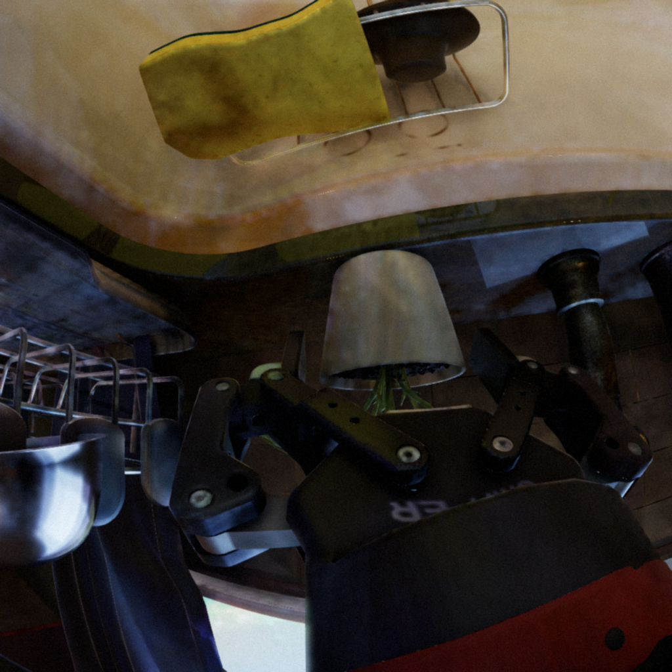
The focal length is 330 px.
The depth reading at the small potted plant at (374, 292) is 15.7 cm.
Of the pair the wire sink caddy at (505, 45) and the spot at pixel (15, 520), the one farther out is the wire sink caddy at (505, 45).
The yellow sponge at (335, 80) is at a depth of 12.6 cm.
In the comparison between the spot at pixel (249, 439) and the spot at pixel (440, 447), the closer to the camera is the spot at pixel (440, 447).
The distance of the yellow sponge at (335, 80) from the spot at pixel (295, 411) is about 14.7 cm.
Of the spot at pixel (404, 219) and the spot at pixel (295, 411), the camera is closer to the spot at pixel (295, 411).
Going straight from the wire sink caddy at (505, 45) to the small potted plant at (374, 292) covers 14.9 cm.
